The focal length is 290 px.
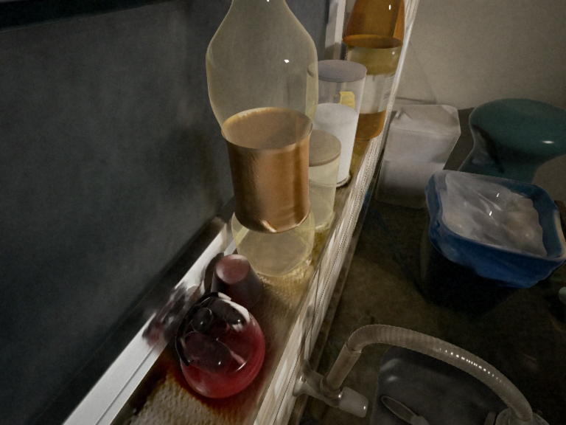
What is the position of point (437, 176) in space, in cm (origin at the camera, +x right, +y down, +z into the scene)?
(33.7, -7.8, 62.5)

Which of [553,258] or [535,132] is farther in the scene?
[535,132]

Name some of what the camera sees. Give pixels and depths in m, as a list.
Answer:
- bin (454, 270): 0.553 m
- white storage tub (421, 129): 0.743 m
- clear yellowish bottle (278, 54): 0.133 m
- small red container (219, 347): 0.164 m
- flexible gooseneck tap (330, 385): 0.342 m

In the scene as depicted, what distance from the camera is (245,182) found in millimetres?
185

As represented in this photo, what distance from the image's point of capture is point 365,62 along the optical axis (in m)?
0.345

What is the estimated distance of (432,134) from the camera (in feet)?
2.361

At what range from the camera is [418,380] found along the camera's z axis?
2.107 ft

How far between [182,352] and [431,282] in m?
0.595

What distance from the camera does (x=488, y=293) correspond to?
558mm

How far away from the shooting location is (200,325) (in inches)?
6.55

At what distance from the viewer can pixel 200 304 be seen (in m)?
0.182

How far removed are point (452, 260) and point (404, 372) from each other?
308mm

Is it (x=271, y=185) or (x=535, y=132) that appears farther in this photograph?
(x=535, y=132)

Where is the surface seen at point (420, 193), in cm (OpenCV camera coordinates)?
(40.4, -5.5, 84.2)

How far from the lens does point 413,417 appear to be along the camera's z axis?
57.4cm

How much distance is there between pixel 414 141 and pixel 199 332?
741 millimetres

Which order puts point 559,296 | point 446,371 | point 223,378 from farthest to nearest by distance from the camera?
point 559,296 → point 446,371 → point 223,378
